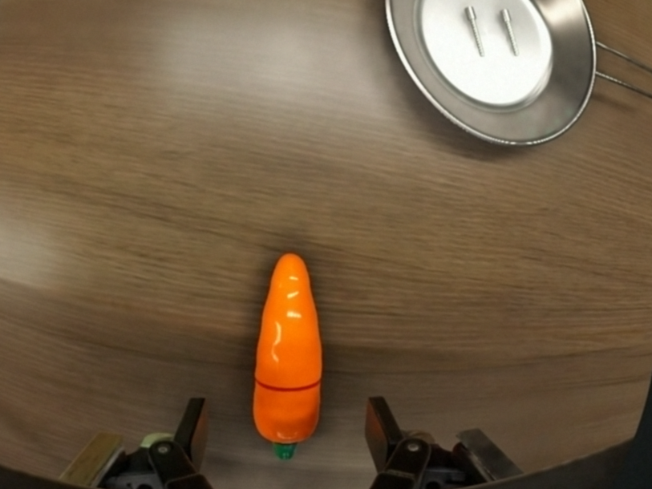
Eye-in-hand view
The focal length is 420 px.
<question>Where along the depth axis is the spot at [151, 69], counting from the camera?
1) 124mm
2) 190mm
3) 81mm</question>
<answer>2</answer>
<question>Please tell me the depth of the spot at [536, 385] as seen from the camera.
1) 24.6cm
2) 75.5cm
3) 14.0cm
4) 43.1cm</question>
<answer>1</answer>
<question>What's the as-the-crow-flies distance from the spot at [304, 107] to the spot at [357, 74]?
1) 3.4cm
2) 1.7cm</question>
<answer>1</answer>
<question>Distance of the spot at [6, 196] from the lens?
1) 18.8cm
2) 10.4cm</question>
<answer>1</answer>
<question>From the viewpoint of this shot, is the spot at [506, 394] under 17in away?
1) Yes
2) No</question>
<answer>1</answer>
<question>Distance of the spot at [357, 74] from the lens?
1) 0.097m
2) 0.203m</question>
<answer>2</answer>
